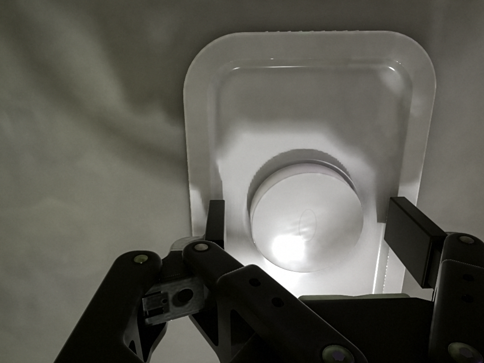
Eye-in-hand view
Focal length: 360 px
Operator: How far left/right must the TCP travel to sit in line with pixel (57, 288), in cm?
Robot: 14.2 centimeters left
Operator: In the wrist view, how should the gripper be shifted to sit in line with pixel (173, 19), in cm?
Robot: 6.1 centimeters left / 8.4 centimeters up
Operator: Operator question: how far should I jog the arm left/right and up/down to center on pixel (28, 52), in cm?
Robot: 13.1 centimeters left / 7.0 centimeters up
Operator: vertical offset, wrist-cam image, gripper line to pixel (57, 288)
[cm]
Robot: 6.6 centimeters down
